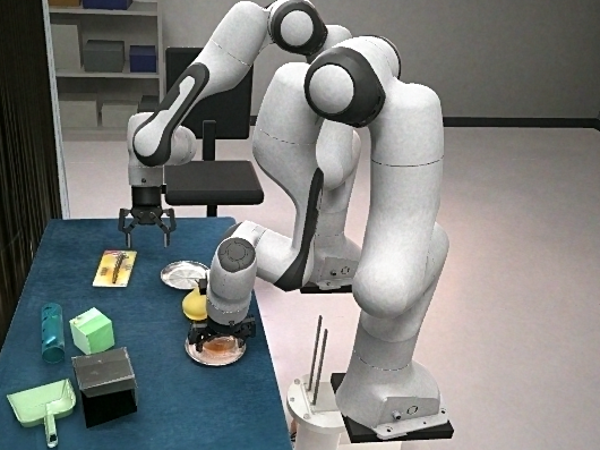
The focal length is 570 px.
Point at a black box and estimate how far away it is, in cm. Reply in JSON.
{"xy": [101, 378], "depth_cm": 106.4}
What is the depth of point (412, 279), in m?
0.887
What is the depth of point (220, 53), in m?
1.242
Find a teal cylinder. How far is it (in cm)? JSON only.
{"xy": [50, 336], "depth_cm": 124.3}
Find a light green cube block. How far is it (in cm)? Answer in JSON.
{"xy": [99, 332], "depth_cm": 124.5}
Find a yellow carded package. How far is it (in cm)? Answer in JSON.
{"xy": [112, 273], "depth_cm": 151.9}
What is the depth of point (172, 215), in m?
1.454
